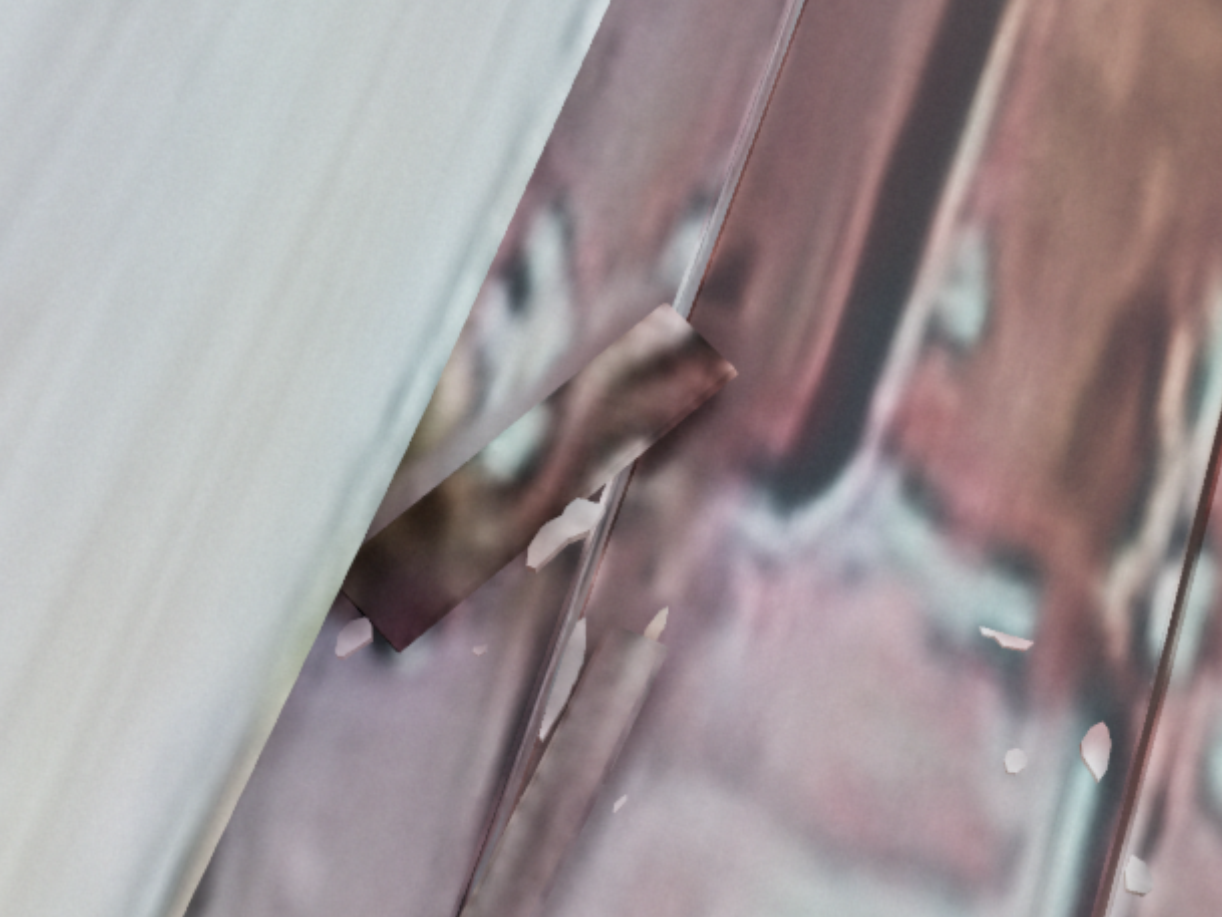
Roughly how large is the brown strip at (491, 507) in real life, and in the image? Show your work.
Real span ≈ 6.9 cm
Endpoints: (363, 613), (701, 335)
Apparent span = sqrt((701 - 363)^2 + (613 - 335)^2) = 438 px
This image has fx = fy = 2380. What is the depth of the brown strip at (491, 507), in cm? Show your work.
Depth = focal length * real span / apparent span = 2380 * 6.9 / 438 = 37.5 cm
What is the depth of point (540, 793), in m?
0.35
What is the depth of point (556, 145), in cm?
39.5
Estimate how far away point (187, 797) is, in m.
0.32
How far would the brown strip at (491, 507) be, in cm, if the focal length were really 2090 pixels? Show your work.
Depth = focal length * real span / apparent span = 2090 * 6.9 / 438 = 32.9 cm
